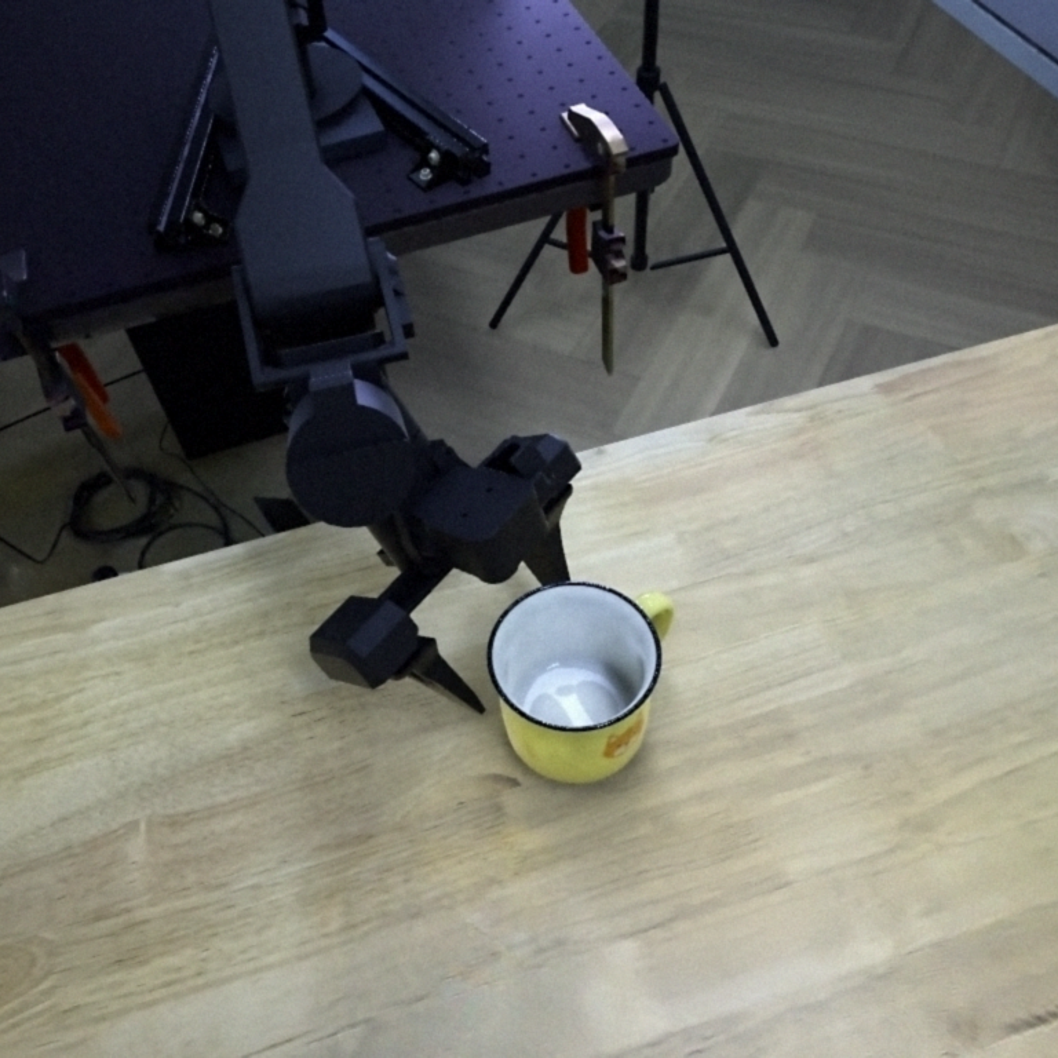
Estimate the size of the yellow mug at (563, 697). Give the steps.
True size ~ 11.6 cm
Edge pixels: (545, 776), (591, 583)
Size in pixels = sqrt((591 - 545)**2 + (776 - 583)**2) = 198 px
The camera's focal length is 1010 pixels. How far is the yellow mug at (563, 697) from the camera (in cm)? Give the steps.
Distance = focal length * true size / size in pixels = 1010 * 11.6 / 198 = 59.2 cm
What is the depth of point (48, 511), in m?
1.69
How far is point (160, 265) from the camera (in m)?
0.82
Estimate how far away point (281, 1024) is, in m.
0.54
